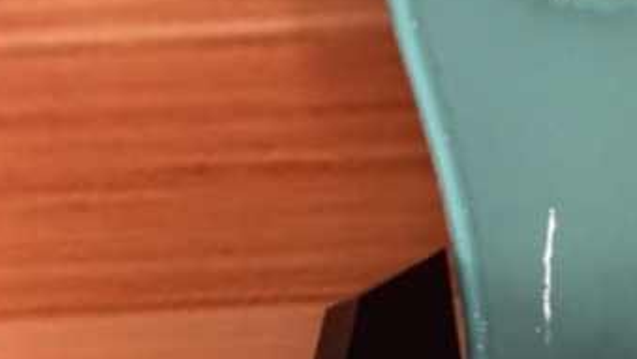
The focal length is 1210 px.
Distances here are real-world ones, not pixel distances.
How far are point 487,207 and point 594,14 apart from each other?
0.052 feet

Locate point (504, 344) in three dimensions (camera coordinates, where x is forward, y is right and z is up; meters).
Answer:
(0.092, 0.014, -0.012)

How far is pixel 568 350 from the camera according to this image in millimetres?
93

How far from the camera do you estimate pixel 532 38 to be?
3.25 inches

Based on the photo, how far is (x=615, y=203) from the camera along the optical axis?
0.294 ft

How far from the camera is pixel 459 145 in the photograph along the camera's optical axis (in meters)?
0.085

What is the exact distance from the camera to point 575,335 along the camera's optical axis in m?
0.093

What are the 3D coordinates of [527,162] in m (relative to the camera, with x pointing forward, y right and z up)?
(0.088, 0.015, 0.001)

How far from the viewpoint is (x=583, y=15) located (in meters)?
0.082

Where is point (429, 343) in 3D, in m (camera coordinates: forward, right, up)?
(0.081, 0.007, -0.011)

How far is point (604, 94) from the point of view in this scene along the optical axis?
8.5 cm

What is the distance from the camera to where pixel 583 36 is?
8.3 cm

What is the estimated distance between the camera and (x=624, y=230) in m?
0.090
